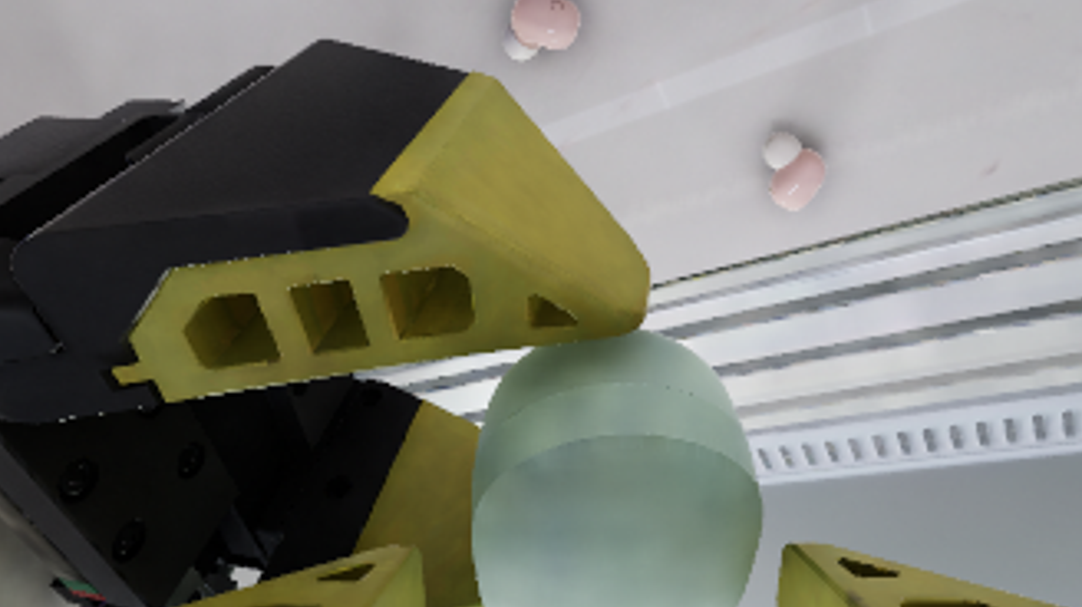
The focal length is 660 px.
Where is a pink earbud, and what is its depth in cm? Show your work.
Pixel: (526, 37)
Edge pixels: (508, 24), (580, 24)
Apparent span = 580 - 508 = 72 px
Real span ~ 2.3 cm
Distance from the camera = focal length * real span / apparent span = 660 * 2.3 / 72 = 21.1 cm
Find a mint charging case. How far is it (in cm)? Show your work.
Pixel: (569, 509)
Edge pixels: (471, 493), (761, 493)
Apparent span = 761 - 471 = 290 px
Real span ~ 3.7 cm
Distance from the camera = focal length * real span / apparent span = 660 * 3.7 / 290 = 8.4 cm
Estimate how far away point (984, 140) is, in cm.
21.8
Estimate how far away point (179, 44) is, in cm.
24.9
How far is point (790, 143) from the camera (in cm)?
22.0
